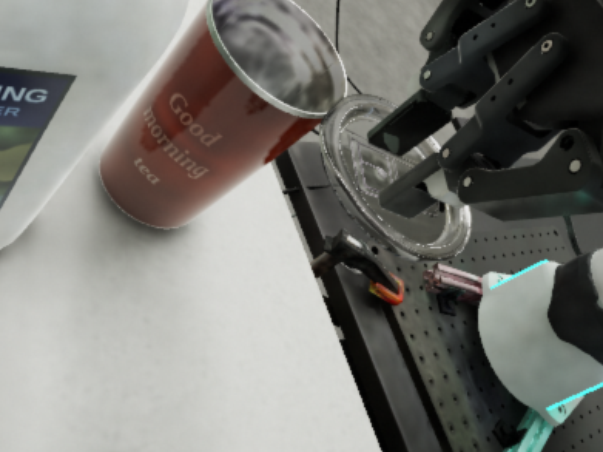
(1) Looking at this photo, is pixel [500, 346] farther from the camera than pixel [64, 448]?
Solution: yes
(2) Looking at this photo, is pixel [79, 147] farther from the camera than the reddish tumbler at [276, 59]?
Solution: no
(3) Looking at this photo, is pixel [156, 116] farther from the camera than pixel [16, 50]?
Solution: yes
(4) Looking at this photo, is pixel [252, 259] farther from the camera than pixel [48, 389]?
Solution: yes
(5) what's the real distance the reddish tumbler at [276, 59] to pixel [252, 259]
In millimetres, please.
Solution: 140 mm
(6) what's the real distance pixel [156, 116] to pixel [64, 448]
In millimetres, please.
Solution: 175 mm
